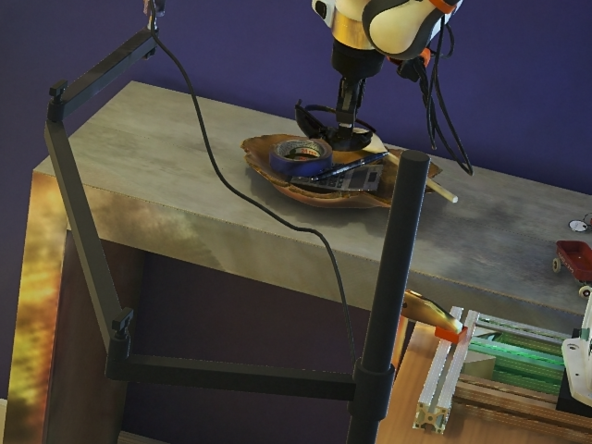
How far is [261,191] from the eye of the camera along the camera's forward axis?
3487 millimetres

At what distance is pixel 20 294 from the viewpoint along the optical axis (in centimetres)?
351.8

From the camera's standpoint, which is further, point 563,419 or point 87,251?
point 563,419

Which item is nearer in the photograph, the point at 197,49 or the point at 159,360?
the point at 159,360

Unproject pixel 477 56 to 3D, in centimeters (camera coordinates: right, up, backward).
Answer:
(29.1, 26.5, -365.5)

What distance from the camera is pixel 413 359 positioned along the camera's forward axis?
118.25 inches

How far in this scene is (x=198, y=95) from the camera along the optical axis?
149.71 inches

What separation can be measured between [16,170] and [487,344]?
1.226 m

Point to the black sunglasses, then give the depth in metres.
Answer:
(316, 128), 3.410 metres

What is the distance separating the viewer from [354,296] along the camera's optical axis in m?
3.360

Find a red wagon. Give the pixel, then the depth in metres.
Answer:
(577,263), 3.366 metres

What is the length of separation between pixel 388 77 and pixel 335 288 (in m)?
0.487

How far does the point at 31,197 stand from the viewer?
3449 mm

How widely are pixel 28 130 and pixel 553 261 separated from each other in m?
1.012

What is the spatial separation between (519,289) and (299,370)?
1038 millimetres

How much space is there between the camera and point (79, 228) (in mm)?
2499

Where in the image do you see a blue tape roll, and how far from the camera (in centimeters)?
[277,149], 351.8 centimeters

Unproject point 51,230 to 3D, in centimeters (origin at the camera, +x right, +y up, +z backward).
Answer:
(-37.1, -1.3, -346.1)

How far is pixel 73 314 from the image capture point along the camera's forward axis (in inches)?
141.85

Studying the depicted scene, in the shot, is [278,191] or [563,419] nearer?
[563,419]

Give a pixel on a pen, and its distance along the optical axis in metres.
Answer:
(343, 168), 3.501 metres
